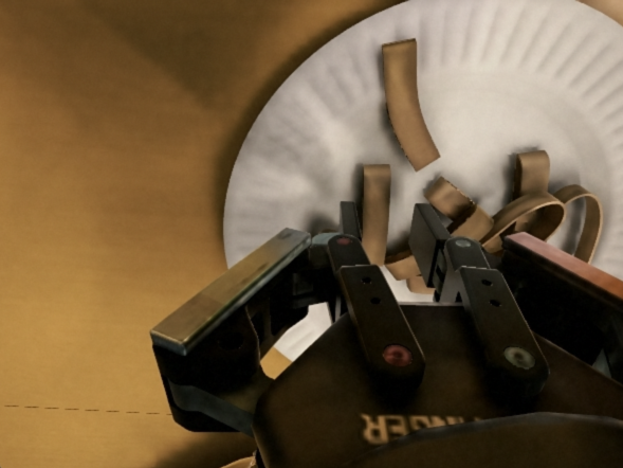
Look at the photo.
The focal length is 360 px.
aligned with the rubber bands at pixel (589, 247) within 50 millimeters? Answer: nope
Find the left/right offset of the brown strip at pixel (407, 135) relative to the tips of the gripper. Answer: right by 10 millimeters
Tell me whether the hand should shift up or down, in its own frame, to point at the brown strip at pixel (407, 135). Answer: up
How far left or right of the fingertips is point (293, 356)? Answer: left by 47 millimeters
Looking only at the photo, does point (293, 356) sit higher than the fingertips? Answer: nope
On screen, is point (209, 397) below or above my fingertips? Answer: below
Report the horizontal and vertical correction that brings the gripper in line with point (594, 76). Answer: right by 84 millimeters, then up by 61 millimeters
